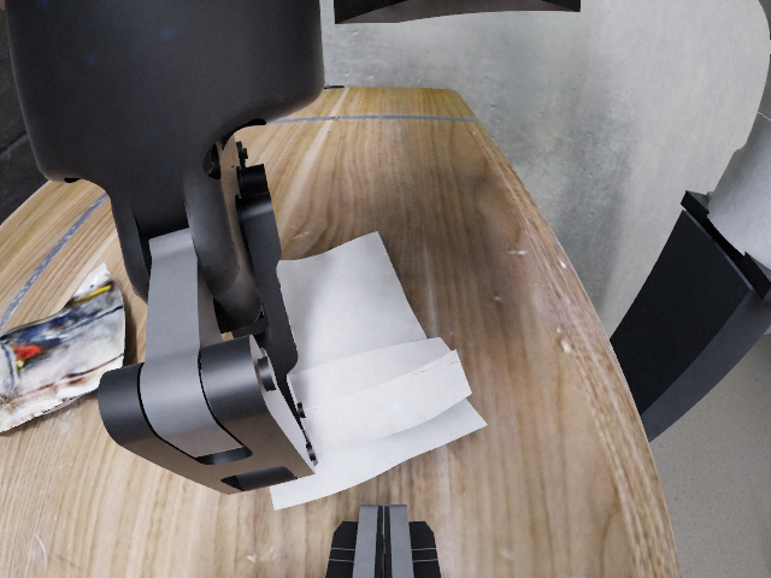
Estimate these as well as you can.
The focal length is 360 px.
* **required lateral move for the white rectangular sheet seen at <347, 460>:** Left.
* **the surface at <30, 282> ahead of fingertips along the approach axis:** 15 cm.
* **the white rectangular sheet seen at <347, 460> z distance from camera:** 13 cm.
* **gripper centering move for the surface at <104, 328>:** Left by 17 cm, up by 3 cm.
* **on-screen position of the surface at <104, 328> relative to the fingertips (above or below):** Above.
